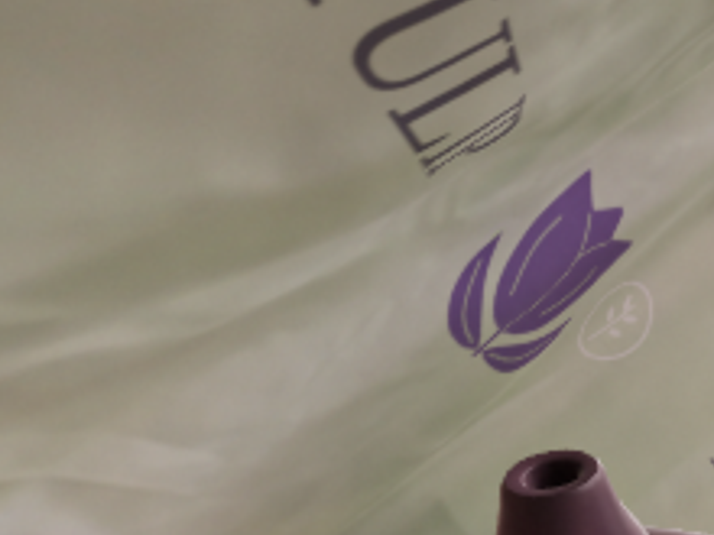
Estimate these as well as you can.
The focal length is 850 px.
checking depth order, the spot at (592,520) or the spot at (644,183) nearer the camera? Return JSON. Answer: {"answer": "spot at (592,520)"}
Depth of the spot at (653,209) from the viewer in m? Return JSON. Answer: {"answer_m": 0.56}
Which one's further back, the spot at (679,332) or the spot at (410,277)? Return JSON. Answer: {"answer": "spot at (679,332)"}
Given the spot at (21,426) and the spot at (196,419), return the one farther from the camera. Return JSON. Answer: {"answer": "spot at (196,419)"}
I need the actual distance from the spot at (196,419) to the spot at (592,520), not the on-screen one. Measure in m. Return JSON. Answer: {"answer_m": 0.38}
